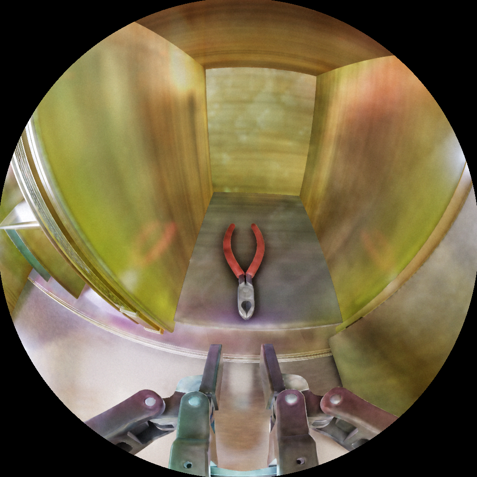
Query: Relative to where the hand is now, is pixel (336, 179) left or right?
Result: right
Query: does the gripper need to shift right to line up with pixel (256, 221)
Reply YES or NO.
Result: YES
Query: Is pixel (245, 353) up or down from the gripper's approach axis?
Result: down
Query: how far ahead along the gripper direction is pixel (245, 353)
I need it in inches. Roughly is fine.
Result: roughly 1 in
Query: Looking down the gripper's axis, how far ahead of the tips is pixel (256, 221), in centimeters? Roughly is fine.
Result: roughly 16 cm
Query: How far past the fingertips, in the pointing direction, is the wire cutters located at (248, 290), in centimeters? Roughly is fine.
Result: roughly 6 cm
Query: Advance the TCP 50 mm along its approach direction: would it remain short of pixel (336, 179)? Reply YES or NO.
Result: YES
